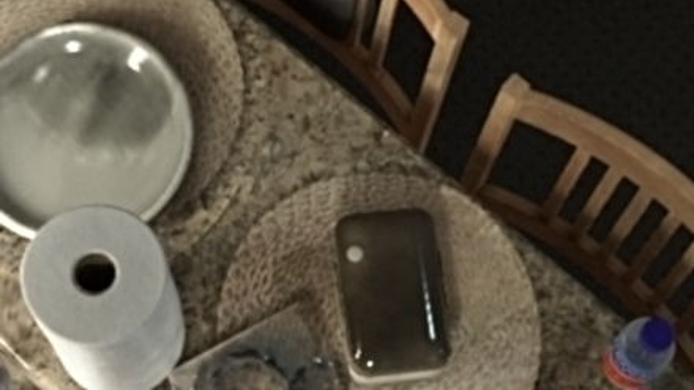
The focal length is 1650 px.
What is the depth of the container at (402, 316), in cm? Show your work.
Actual size ≈ 19.3 cm
Edge pixels: (382, 210), (401, 380)
Size in the image = √((401 - 382)² + (380 - 210)²) = 171 px
Depth = focal length · actual size / size in the image = 1650 · 19.3 / 171 = 186.2 cm
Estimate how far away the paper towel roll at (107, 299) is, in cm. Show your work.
Actual size ≈ 13.6 cm
Edge pixels: (38, 323), (171, 278)
Size in the image = √((171 - 38)² + (323 - 278)²) = 140 px
Depth = focal length · actual size / size in the image = 1650 · 13.6 / 140 = 160.3 cm
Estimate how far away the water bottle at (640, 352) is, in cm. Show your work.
Actual size ≈ 5.9 cm
Edge pixels: (621, 333), (660, 372)
Size in the image = √((660 - 621)² + (372 - 333)²) = 55 px
Depth = focal length · actual size / size in the image = 1650 · 5.9 / 55 = 177.0 cm
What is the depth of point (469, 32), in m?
3.146
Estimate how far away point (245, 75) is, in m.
2.047
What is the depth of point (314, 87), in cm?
204.6
